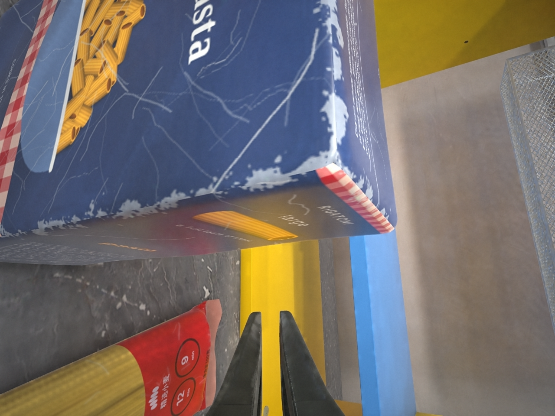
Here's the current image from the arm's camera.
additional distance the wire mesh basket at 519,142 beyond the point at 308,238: 35.2 centimeters
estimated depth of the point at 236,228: 10.1 centimeters
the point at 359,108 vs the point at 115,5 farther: The point at 115,5
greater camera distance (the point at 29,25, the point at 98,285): The point at 98,285
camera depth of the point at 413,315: 55.9 centimeters
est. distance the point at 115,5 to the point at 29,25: 7.9 centimeters
